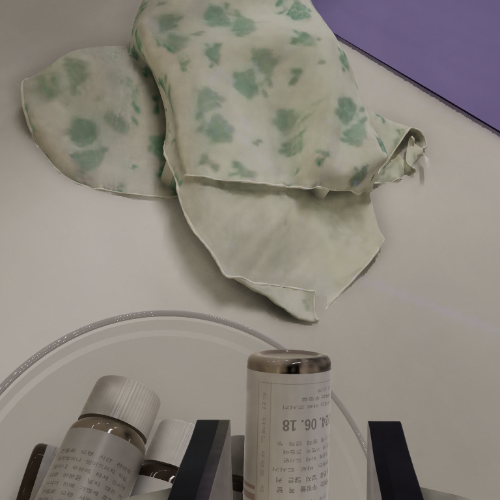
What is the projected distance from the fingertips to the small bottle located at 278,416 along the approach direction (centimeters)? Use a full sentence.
The along-axis distance from the fingertips to the small bottle located at 278,416 works out to 2.7 centimeters.
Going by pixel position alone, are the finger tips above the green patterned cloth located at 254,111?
No.
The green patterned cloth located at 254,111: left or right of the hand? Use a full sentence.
With respect to the fingers, the green patterned cloth is located on the left.
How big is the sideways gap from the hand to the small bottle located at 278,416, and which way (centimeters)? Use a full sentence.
I need to move sideways to line up with the small bottle located at 278,416, and the move is 0.6 centimeters left.
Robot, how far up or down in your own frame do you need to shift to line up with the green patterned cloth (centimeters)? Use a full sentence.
In the end effector frame, the vertical misalignment between the approach axis and the green patterned cloth is 7.8 centimeters up.
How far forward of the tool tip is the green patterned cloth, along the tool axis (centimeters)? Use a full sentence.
Along the tool axis, the green patterned cloth sits beyond the tool tip by 17.7 centimeters.
